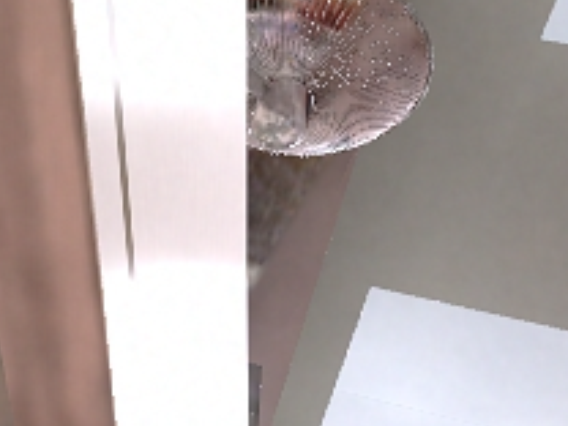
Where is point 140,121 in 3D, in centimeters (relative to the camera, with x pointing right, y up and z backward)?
(-2.7, 1.6, -12.2)

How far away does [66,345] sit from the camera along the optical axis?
9.8 cm

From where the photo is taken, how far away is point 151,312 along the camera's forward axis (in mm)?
133

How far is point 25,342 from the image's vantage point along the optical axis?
0.321 feet

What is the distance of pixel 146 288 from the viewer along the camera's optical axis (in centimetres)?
12.7

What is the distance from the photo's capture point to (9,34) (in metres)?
0.083

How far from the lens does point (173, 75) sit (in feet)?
0.519

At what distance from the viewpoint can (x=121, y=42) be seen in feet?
0.353

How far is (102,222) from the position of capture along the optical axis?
0.095 meters

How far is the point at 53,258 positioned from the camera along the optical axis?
0.305 feet
